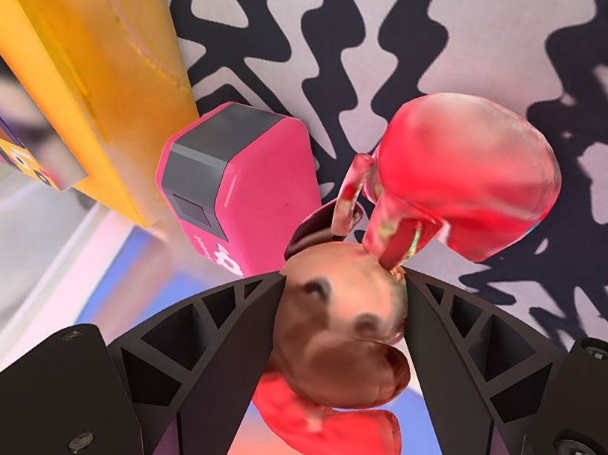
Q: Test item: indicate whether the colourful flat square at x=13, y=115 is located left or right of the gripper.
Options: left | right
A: left
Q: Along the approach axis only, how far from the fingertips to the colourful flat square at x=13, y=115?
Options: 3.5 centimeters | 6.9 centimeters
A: 6.9 centimeters
